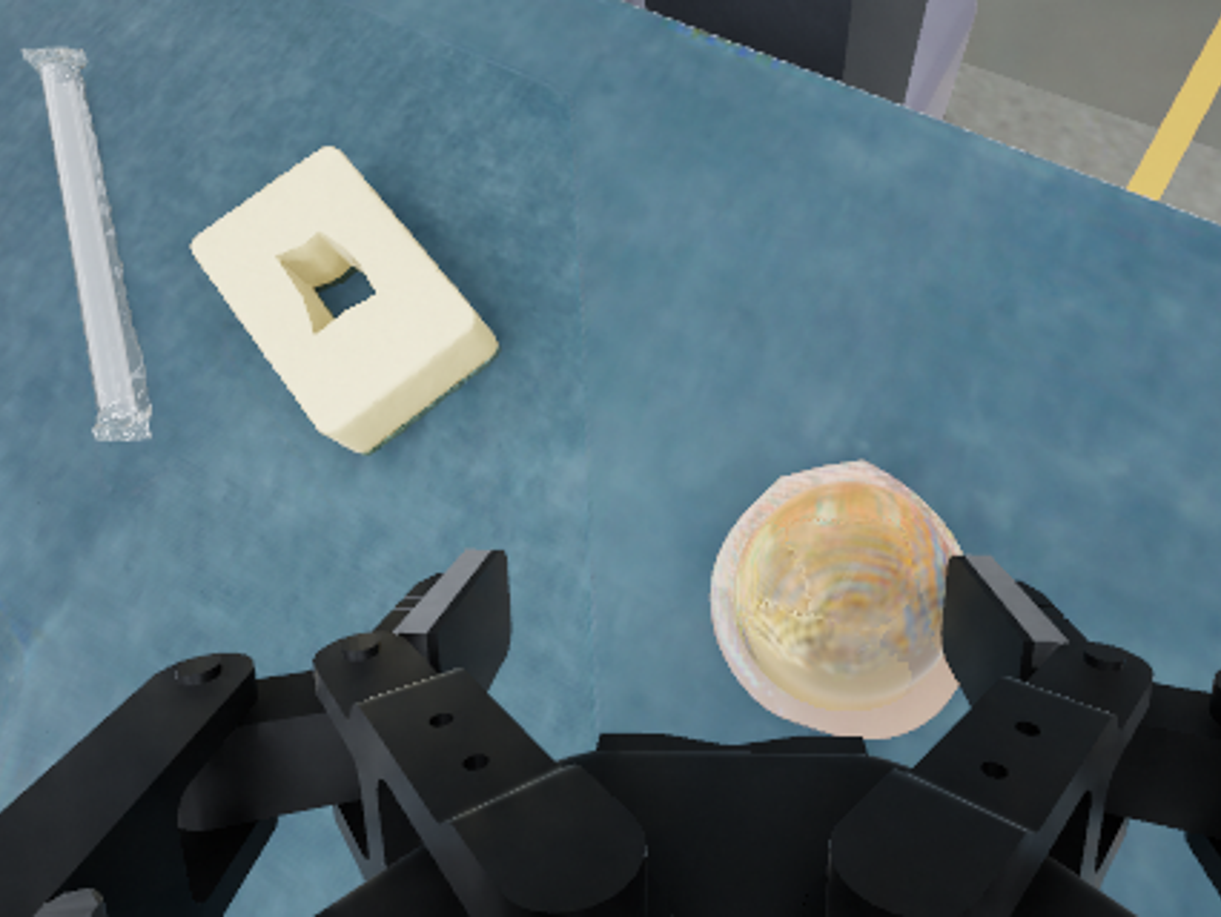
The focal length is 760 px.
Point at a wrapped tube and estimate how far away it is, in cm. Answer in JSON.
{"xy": [124, 388], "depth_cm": 30.6}
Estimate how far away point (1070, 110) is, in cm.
119.7
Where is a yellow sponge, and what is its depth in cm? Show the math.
Position in the image: (310, 230)
Opposite edges: (260, 190), (429, 412)
Size in pixels = √((429 − 260)² + (412 − 190)²) = 279 px
True size ≈ 11.3 cm
Depth = focal length × true size ÷ size in pixels = 760 × 11.3 ÷ 279 = 30.8 cm
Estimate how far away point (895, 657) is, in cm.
21.4
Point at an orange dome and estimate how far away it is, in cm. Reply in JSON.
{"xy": [864, 640], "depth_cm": 21.2}
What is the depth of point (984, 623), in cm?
12.7
